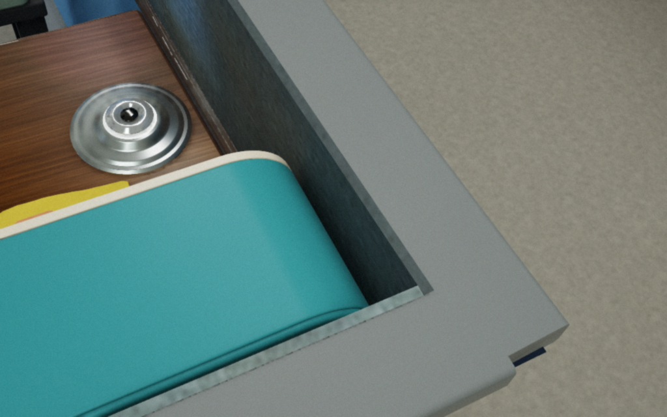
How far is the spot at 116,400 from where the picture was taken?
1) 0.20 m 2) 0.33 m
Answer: 2
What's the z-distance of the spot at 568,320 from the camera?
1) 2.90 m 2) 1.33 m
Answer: 2
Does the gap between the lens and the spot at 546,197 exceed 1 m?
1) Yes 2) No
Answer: 1
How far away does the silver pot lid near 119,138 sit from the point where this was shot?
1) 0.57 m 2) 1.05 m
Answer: 1
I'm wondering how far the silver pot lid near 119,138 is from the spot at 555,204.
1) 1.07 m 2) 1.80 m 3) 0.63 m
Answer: 1
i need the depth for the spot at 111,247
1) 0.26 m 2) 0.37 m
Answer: 2
